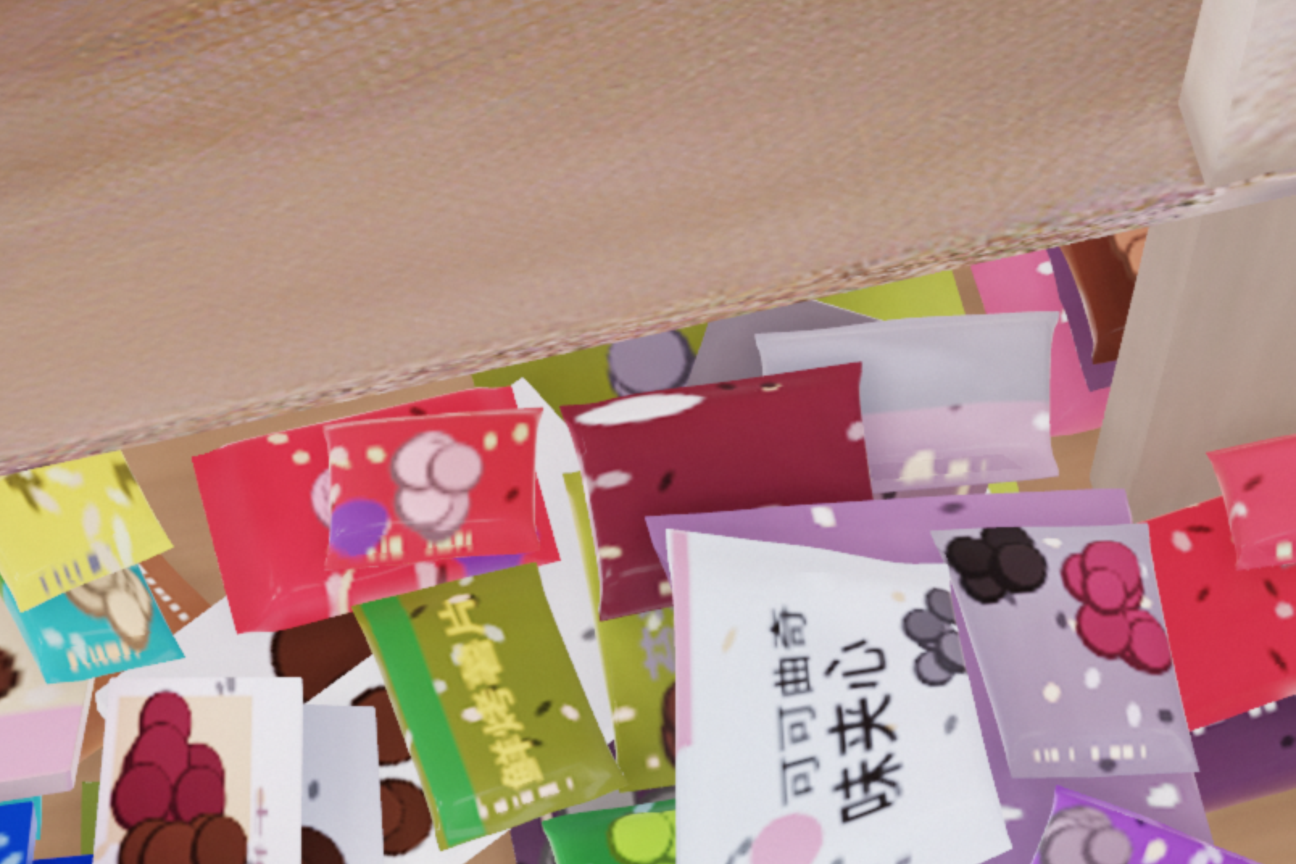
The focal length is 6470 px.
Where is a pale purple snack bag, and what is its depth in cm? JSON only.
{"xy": [1093, 632], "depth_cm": 236.3}
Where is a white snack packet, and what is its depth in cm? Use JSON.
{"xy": [784, 729], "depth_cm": 233.3}
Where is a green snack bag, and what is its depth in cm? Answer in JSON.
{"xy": [474, 737], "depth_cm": 241.4}
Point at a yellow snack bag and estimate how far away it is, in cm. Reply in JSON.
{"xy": [15, 519], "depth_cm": 235.2}
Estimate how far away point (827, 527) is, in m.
2.418
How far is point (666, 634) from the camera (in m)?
2.448
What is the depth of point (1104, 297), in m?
2.498
